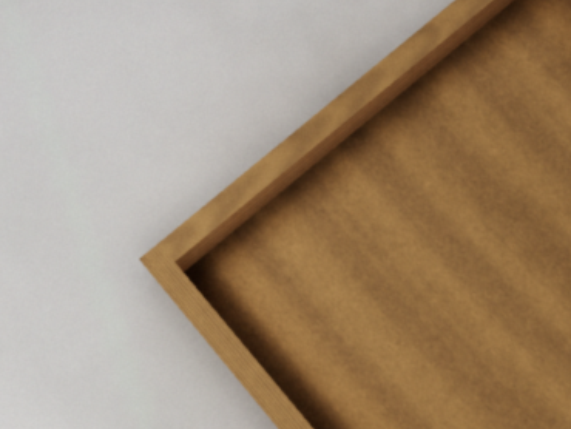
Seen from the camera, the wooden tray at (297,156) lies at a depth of 0.325 m.
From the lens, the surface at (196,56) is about 0.363 m away.
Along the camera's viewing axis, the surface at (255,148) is 0.353 m out.
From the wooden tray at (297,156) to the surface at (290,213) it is 0.022 m.
